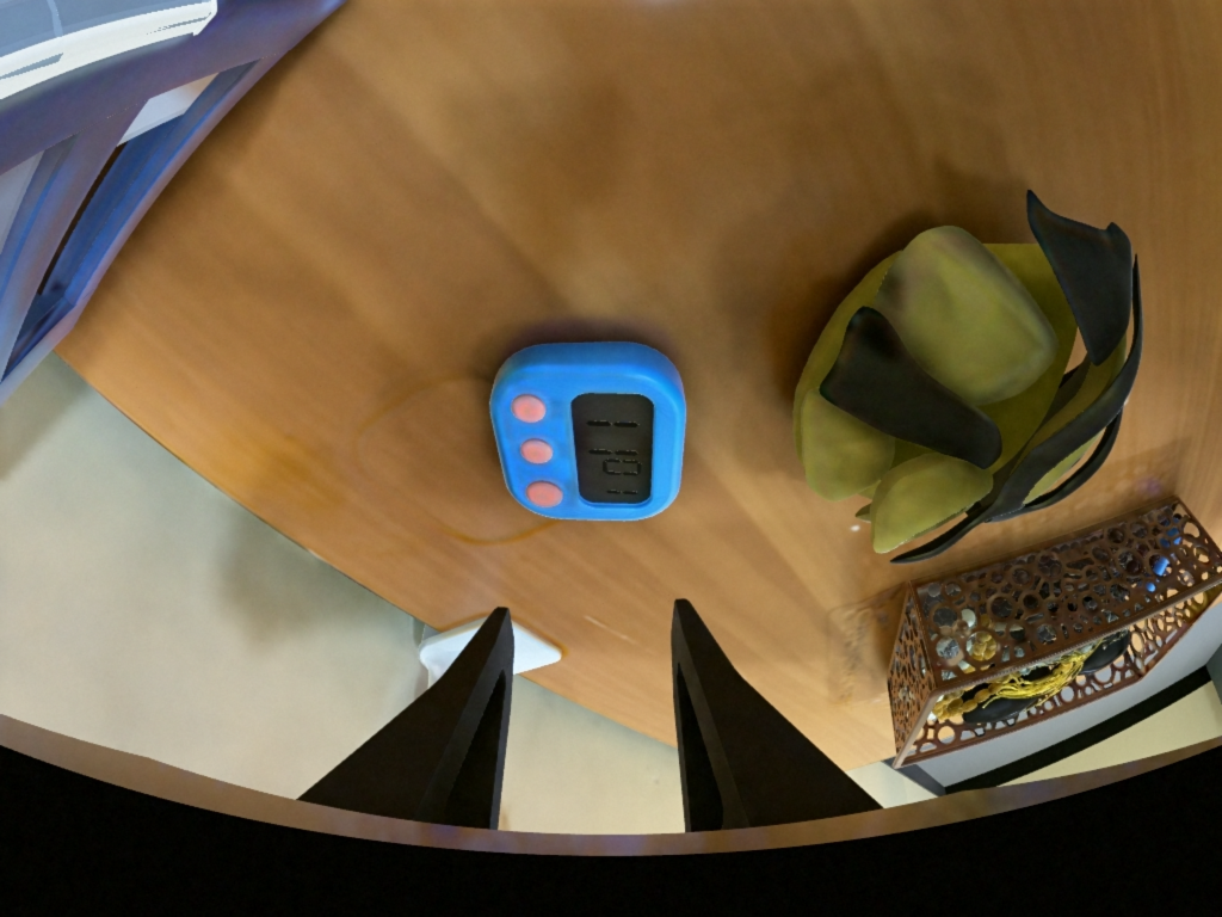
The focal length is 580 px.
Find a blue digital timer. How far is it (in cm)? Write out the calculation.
Location: (609, 407)
Endpoints: (494, 431), (684, 431)
Size in pixels = 684 - 494 = 190 px
True size: about 6.0 cm
Depth = focal length * true size / size in pixels = 580 * 6.0 / 190 = 18.3 cm
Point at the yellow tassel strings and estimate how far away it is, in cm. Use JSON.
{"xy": [1050, 677], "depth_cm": 30.0}
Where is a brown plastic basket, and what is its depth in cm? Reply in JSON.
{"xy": [919, 591], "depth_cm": 27.8}
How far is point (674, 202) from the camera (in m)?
0.143
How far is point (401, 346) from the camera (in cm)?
17.4
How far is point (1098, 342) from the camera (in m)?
0.095
